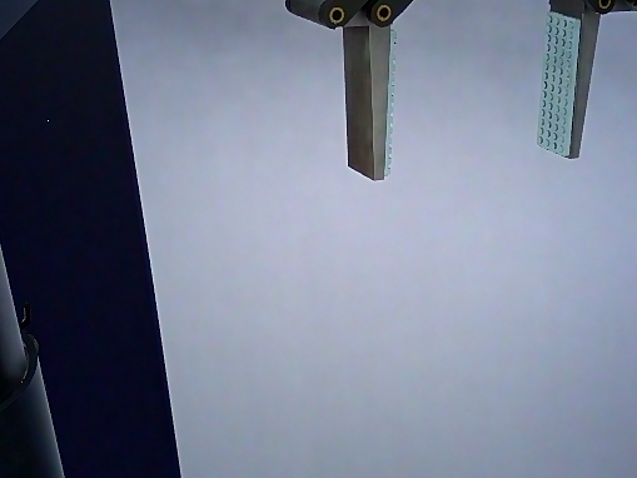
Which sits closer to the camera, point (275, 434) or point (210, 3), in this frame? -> Point (210, 3).
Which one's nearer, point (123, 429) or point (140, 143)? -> Point (140, 143).
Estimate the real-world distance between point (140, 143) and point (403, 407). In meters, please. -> 0.52 m.
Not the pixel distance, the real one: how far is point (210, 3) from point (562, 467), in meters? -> 0.80 m.
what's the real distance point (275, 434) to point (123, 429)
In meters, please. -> 0.40 m.
